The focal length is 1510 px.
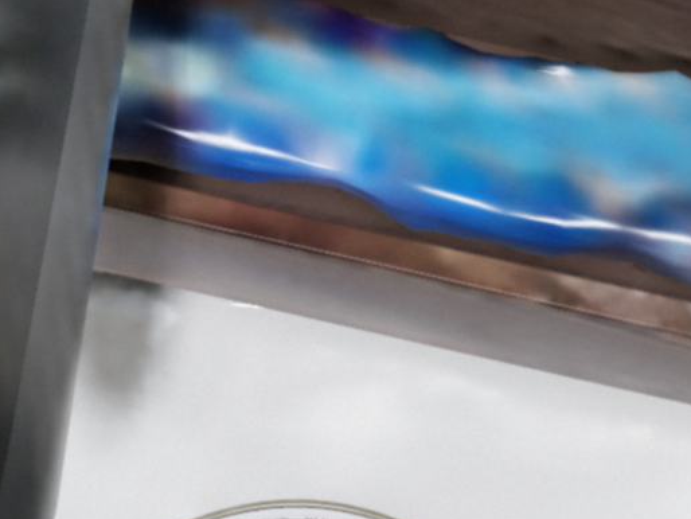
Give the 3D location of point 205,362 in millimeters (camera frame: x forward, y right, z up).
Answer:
(351, -33, -24)

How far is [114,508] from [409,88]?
12.5 cm

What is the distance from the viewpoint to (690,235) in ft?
1.03

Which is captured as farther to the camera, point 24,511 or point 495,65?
point 495,65

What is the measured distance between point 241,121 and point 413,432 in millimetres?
89

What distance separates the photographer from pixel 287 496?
0.36 metres

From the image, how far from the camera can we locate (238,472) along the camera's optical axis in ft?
1.19

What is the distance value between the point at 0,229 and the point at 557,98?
0.693ft

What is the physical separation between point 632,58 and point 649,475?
100mm

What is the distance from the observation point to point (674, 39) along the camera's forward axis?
0.33 meters

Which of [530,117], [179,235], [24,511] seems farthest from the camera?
[530,117]

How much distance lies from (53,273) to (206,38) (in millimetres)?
199

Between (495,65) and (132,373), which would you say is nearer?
(495,65)

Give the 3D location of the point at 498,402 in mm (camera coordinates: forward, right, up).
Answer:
(357, 36, -33)

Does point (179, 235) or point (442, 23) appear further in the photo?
point (442, 23)

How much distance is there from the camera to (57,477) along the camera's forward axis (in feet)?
0.42

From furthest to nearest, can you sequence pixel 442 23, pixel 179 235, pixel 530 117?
1. pixel 442 23
2. pixel 530 117
3. pixel 179 235

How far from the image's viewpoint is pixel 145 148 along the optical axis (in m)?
0.32

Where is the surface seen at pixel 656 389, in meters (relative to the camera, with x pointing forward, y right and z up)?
(0.323, 0.065, -0.027)

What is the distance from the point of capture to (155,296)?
348 mm

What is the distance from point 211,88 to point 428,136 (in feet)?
0.15

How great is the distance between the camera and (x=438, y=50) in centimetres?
32.6

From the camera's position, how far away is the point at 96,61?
0.475 ft
